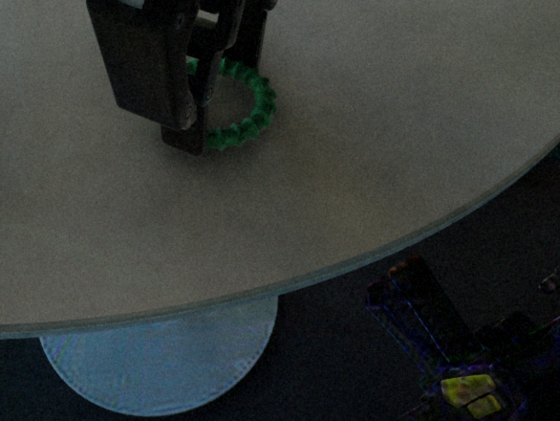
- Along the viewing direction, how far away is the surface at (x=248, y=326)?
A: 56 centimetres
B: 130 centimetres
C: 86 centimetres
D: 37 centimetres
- B: 130 centimetres
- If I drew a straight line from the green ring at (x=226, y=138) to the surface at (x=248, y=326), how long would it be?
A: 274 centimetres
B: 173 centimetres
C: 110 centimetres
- C: 110 centimetres
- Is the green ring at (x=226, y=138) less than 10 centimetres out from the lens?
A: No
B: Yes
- A: No
